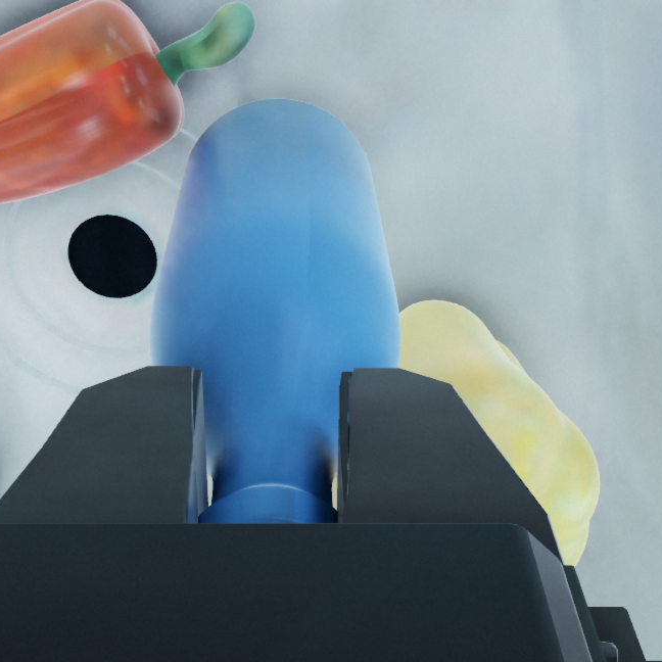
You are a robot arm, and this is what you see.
What lateral and vertical jog brings the TCP onto the line toward the red pepper seen at (x=66, y=67), in inches? Answer in JSON. Positive means left and down.
=> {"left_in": 1.3, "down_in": -0.8}
how far forward along the gripper's pointing direction is the red pepper seen at (x=66, y=67) relative to the finger tips
Use inches. Answer in JSON.
=> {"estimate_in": 3.1}
